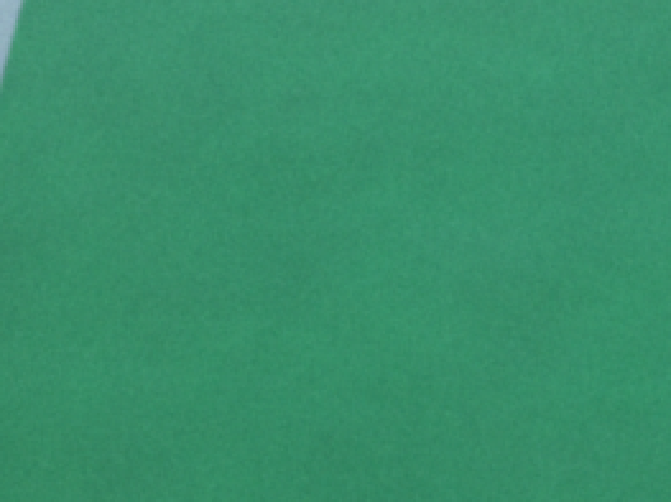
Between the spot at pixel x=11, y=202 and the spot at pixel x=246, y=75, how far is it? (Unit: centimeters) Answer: 1.5 centimeters
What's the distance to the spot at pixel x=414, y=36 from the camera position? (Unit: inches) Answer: 5.0 inches
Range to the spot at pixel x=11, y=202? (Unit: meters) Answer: 0.118 meters
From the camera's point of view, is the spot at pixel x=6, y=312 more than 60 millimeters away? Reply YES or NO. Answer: YES
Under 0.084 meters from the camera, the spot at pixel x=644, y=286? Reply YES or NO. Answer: NO
